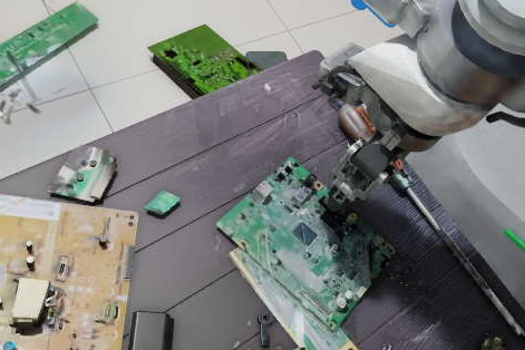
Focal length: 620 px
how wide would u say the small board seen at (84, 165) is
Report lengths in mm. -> 45
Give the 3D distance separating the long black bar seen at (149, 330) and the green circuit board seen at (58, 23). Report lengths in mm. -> 741
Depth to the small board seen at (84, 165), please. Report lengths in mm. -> 580
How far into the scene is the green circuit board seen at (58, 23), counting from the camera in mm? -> 1081
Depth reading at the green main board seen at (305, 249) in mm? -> 612
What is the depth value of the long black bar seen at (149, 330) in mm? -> 510
